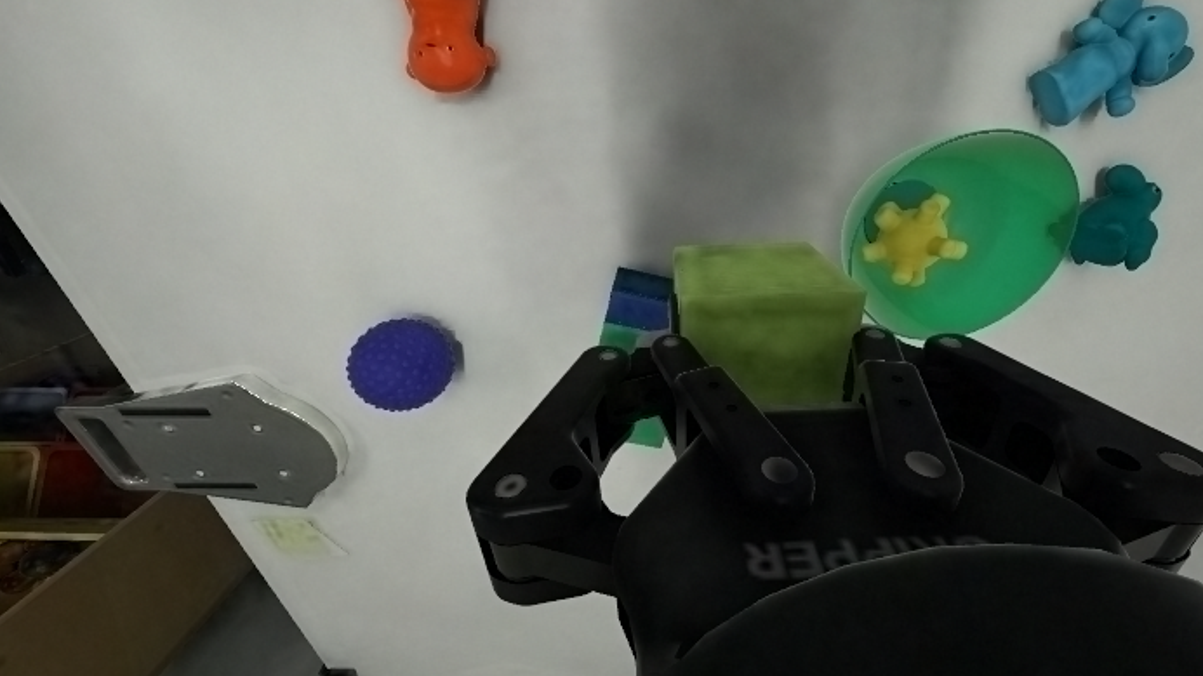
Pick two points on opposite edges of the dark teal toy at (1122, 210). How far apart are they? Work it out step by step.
Physical span: about 7.6 cm
Opposite edges: (1106, 265), (1135, 167)
Span in the image = sqrt((1135 - 1106)^2 + (265 - 167)^2) = 102 px
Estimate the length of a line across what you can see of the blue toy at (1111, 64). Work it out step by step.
Physical span: about 6.1 cm
Opposite edges: (1075, 26), (1133, 87)
Span in the image = sqrt((1133 - 1075)^2 + (87 - 26)^2) = 84 px
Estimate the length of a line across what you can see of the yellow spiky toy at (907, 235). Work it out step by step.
Physical span: about 6.5 cm
Opposite edges: (896, 205), (924, 279)
Span in the image = sqrt((924 - 896)^2 + (279 - 205)^2) = 79 px
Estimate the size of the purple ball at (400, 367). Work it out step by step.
Physical span: about 8.1 cm
Opposite edges: (400, 320), (400, 411)
Span in the image = 411 - 320 = 91 px
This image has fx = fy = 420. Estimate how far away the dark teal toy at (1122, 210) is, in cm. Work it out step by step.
Depth = focal length * physical span / span in the image = 420 * 7.6 / 102 = 31.3 cm
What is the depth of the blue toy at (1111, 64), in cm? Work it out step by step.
Depth = focal length * physical span / span in the image = 420 * 6.1 / 84 = 30.5 cm
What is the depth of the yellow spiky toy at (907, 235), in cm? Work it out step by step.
Depth = focal length * physical span / span in the image = 420 * 6.5 / 79 = 34.6 cm
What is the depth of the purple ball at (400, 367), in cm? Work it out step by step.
Depth = focal length * physical span / span in the image = 420 * 8.1 / 91 = 37.4 cm
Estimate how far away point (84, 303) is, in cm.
40.9
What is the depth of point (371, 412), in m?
0.469
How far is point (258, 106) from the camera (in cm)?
33.0
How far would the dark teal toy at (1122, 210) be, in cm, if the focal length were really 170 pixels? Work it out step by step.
Depth = focal length * physical span / span in the image = 170 * 7.6 / 102 = 12.7 cm
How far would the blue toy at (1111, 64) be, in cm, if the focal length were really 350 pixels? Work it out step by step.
Depth = focal length * physical span / span in the image = 350 * 6.1 / 84 = 25.4 cm
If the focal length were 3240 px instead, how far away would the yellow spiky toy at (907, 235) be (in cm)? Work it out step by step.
Depth = focal length * physical span / span in the image = 3240 * 6.5 / 79 = 266.6 cm
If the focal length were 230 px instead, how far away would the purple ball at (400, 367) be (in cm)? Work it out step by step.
Depth = focal length * physical span / span in the image = 230 * 8.1 / 91 = 20.5 cm
